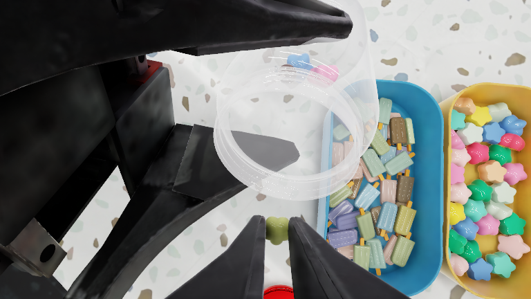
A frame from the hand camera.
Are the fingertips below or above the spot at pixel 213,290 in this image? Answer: above
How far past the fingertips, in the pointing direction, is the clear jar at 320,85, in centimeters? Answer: 1.5 cm
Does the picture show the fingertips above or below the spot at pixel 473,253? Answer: above
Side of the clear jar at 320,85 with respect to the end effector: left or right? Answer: right
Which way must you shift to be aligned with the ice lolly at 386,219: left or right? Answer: right
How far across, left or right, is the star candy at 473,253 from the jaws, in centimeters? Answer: right 19.4 cm
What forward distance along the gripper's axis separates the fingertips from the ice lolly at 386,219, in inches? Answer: 3.3 in
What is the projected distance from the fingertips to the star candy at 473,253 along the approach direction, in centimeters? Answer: 6.0 cm
